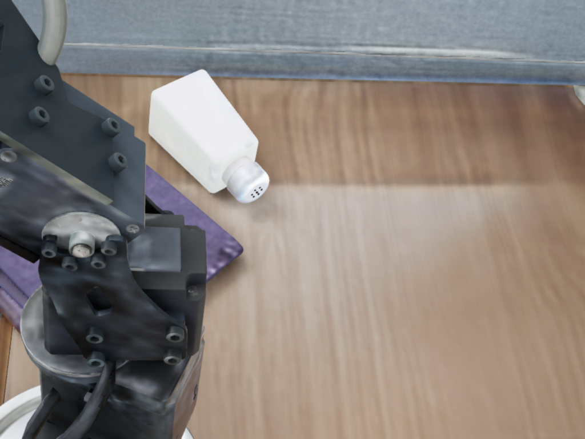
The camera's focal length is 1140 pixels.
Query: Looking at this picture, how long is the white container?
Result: About 7.9 cm
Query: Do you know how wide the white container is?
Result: About 4.3 cm
